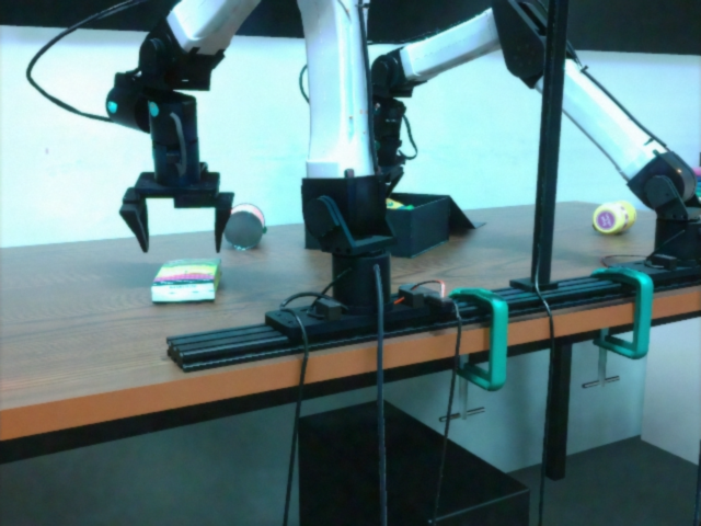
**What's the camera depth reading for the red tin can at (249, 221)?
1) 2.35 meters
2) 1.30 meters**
2

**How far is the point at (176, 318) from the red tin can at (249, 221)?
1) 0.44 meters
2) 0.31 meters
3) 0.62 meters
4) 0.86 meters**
1

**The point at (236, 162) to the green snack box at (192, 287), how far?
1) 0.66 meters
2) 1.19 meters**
1

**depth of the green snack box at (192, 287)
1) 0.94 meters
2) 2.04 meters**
1

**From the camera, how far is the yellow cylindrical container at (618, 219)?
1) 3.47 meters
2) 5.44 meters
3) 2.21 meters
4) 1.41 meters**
4

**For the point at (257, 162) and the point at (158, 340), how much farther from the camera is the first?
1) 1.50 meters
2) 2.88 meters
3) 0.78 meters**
3

